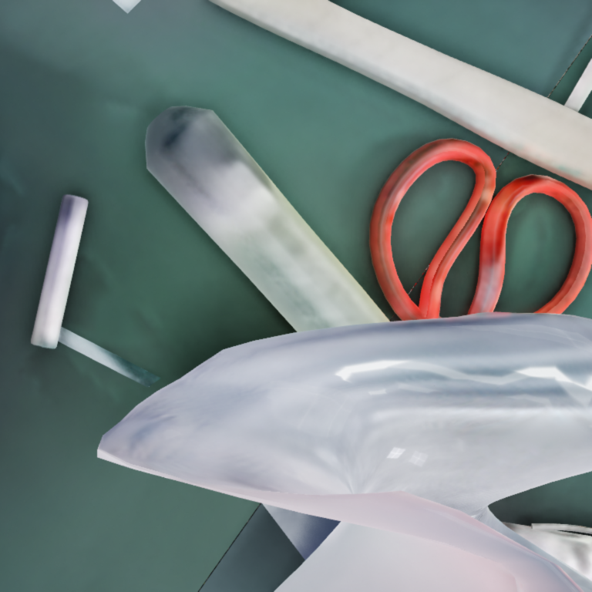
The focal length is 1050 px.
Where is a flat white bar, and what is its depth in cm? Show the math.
Pixel: (386, 58)
Endpoints: (401, 93), (424, 45)
Apparent size = sqrt((424 - 401)^2 + (93 - 45)^2) = 53 px
Physical size ≈ 2.6 cm
Distance = focal length * physical size / apparent size = 1050 * 2.6 / 53 = 51.5 cm
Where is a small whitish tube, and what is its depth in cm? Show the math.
Pixel: (68, 217)
Endpoints: (42, 347), (76, 195)
Apparent size = sqrt((76 - 42)^2 + (347 - 195)^2) = 156 px
Physical size ≈ 8.1 cm
Distance = focal length * physical size / apparent size = 1050 * 8.1 / 156 = 54.5 cm
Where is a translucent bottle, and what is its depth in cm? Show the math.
Pixel: (266, 233)
Endpoints: (228, 256), (290, 204)
Apparent size = sqrt((290 - 228)^2 + (256 - 204)^2) = 81 px
Physical size ≈ 4.1 cm
Distance = focal length * physical size / apparent size = 1050 * 4.1 / 81 = 53.1 cm
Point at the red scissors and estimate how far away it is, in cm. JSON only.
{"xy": [492, 240], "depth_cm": 53.5}
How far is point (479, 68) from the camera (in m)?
0.531
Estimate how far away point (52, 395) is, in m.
0.559
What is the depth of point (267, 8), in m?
0.538
